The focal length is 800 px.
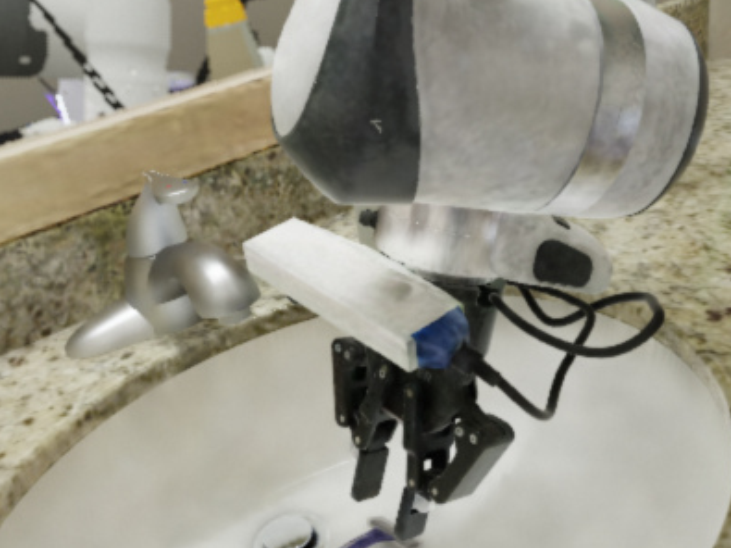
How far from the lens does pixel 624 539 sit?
0.49 metres

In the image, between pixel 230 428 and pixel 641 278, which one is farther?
pixel 230 428

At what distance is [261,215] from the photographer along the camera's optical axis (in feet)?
2.24

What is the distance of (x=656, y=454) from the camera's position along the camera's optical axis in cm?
51.0

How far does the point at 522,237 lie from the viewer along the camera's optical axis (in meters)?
0.42

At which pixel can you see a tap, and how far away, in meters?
(171, 280), 0.524 meters

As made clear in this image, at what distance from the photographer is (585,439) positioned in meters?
0.56

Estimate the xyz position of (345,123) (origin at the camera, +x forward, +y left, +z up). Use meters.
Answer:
(0.289, 0.008, 0.054)

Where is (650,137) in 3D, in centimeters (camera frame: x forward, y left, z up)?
(32.1, -11.0, 5.3)

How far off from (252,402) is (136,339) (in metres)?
0.12

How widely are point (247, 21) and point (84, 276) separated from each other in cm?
23.9

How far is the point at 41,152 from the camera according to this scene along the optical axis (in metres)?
0.56

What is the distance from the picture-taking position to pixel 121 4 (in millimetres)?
580

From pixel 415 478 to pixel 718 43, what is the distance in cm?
79.0

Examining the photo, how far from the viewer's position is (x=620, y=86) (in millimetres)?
311

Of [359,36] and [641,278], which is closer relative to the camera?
[359,36]

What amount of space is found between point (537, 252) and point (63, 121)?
14.13 inches
